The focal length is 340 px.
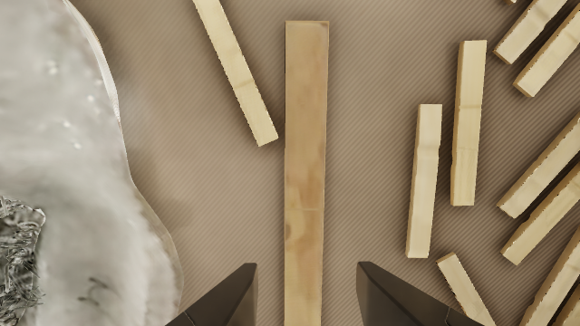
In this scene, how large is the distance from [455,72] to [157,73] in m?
0.134

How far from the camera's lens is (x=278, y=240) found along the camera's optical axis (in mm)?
167

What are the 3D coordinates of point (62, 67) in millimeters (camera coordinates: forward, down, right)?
(116, -33, -78)

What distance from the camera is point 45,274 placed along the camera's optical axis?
0.507ft

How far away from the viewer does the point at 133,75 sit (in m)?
0.152

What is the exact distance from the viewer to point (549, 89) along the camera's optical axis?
0.503 feet

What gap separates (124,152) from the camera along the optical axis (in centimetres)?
12.9

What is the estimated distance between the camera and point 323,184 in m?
0.159

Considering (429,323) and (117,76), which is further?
(117,76)

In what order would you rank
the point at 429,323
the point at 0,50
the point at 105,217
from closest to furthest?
the point at 429,323 → the point at 0,50 → the point at 105,217

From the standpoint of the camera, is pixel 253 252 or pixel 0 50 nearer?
pixel 0 50

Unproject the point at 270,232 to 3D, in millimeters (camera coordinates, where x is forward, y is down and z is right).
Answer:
(166, 34, -10)

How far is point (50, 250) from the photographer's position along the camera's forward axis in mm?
153

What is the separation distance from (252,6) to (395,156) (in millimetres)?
93

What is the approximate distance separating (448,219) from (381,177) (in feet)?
0.131

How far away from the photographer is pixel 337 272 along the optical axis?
171mm

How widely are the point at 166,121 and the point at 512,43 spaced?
157 millimetres

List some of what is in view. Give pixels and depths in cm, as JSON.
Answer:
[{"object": "short wooden stick", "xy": [468, 118], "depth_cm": 15.1}, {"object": "wooden slat", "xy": [301, 297], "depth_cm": 17.0}]
